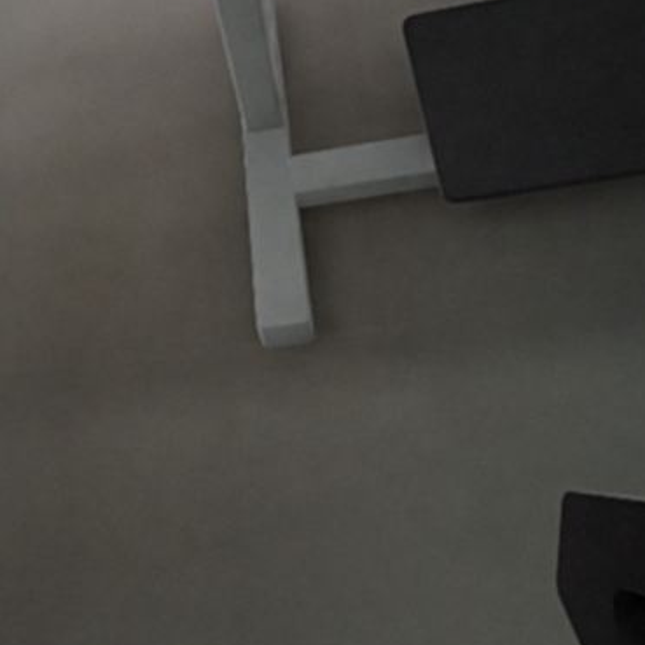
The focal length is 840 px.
In camera coordinates, the point at x=455, y=395 has a depth of 716 millimetres.
In camera coordinates, the point at x=623, y=644 has a depth of 104 millimetres.
In camera coordinates, the point at x=201, y=312 has a depth of 785 millimetres.
In camera coordinates, the point at x=339, y=521 has a depth of 666 millimetres.
In camera coordinates, the point at x=366, y=334 has a depth of 755 millimetres.
